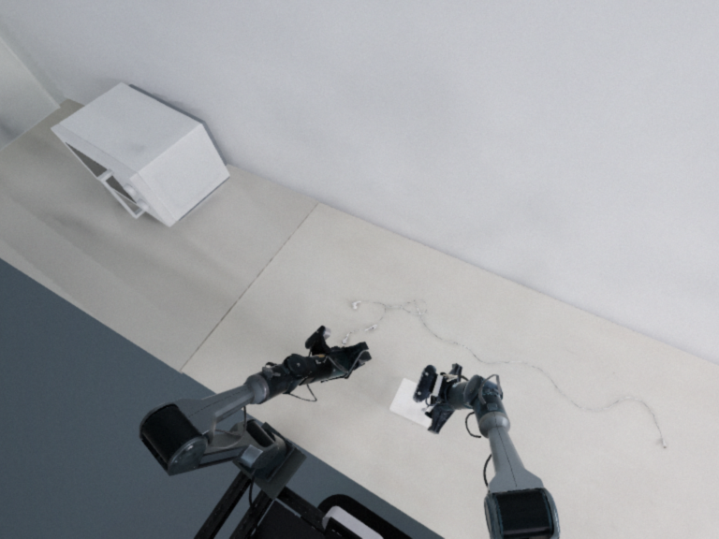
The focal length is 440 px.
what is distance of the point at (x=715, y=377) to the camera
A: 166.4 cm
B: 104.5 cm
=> B: 104.5 cm
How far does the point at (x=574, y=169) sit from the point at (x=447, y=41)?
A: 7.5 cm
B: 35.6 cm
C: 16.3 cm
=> B: 35.6 cm
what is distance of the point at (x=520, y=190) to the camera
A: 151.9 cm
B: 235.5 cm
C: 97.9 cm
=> C: 97.9 cm
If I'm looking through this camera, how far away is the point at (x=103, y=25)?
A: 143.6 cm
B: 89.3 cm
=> A: 143.6 cm
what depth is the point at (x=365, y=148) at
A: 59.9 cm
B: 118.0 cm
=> B: 118.0 cm
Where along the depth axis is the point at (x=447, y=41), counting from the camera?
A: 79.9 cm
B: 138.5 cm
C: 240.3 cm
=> A: 79.9 cm
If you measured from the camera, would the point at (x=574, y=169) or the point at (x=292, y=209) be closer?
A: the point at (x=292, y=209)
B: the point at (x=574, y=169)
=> B: the point at (x=574, y=169)
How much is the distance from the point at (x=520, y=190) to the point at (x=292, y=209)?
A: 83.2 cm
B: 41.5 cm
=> A: 83.2 cm
